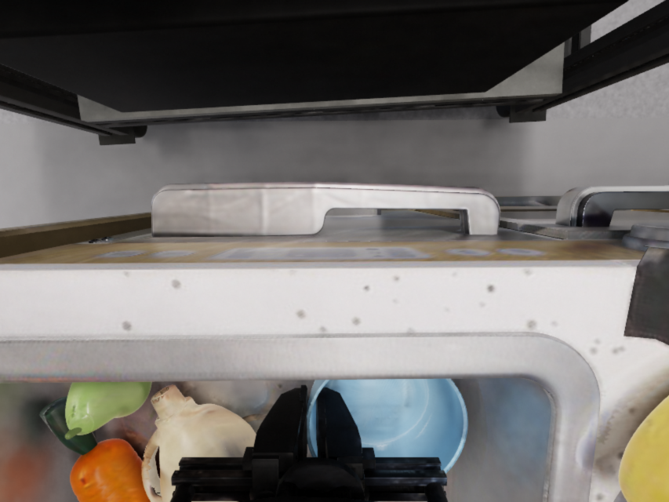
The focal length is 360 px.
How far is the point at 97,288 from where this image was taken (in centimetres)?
11.7

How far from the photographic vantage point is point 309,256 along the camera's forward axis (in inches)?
6.66

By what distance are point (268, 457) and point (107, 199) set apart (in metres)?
0.681

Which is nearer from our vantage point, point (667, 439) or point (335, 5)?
point (667, 439)

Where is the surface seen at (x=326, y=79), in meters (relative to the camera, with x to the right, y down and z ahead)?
(-0.009, -0.173, 0.360)

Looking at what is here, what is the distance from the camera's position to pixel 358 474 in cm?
12.5

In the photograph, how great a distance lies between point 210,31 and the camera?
24.2 cm

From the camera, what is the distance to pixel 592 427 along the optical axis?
5.05 inches

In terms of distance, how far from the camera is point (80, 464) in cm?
17.3

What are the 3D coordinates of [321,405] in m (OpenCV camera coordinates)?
(-0.006, 0.069, 0.159)

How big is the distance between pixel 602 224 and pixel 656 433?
17.8 cm

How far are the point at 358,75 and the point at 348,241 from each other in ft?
0.698

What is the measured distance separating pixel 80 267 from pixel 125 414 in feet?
0.289

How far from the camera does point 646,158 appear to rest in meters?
0.670

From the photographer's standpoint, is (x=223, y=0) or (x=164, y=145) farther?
(x=164, y=145)

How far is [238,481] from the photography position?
12.9 centimetres

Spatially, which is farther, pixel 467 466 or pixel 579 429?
pixel 467 466
